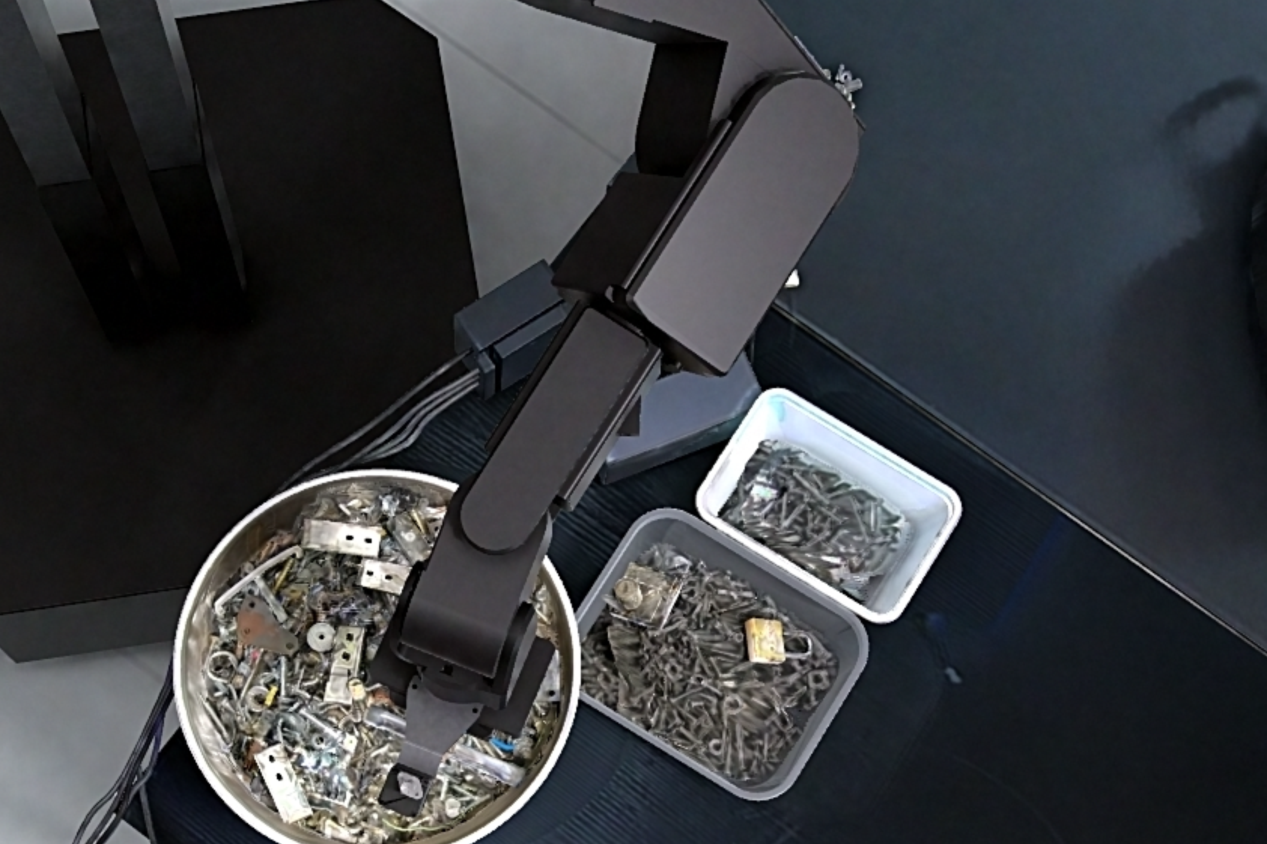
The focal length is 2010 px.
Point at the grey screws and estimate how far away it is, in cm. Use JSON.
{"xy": [745, 763], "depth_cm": 145.9}
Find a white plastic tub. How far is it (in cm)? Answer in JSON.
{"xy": [890, 477], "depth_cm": 146.2}
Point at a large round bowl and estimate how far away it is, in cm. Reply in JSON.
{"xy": [190, 683], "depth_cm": 138.0}
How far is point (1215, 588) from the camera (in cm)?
149.4
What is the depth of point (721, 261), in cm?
110.6
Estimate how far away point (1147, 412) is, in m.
1.52
